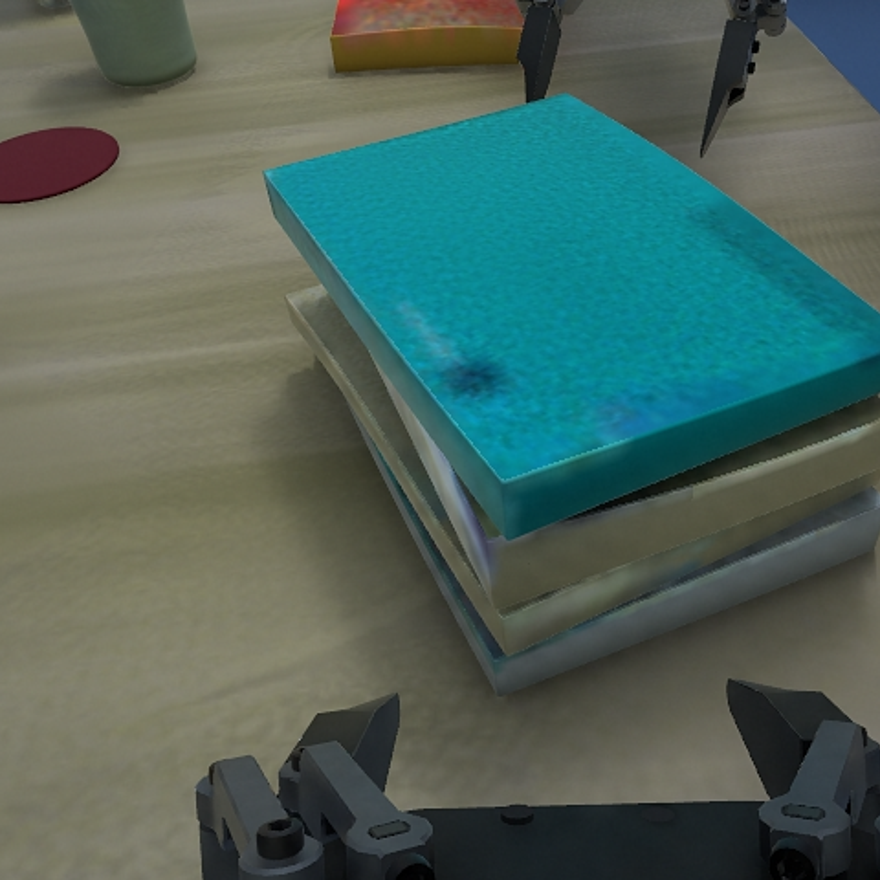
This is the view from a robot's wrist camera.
Need to know: does aligning with the grey book near 855,525 require a leftward move of the jaws?
a) No
b) Yes
a) No
Need to know: does aligning with the point at 15,539 require a leftward move of the jaws?
a) Yes
b) No
a) Yes
Along the gripper's pointing direction, would the grey book near 855,525 lie beyond a 6in advance?
a) Yes
b) No
b) No
Is 8.4in more than the distance from the fingertips to the turquoise book near 527,354?
a) No
b) Yes
b) Yes
How far must the end effector move forward until its tips are level with the point at 15,539?
a) 15.0in
b) 4.4in
c) 27.8in
d) 8.1in
b) 4.4in
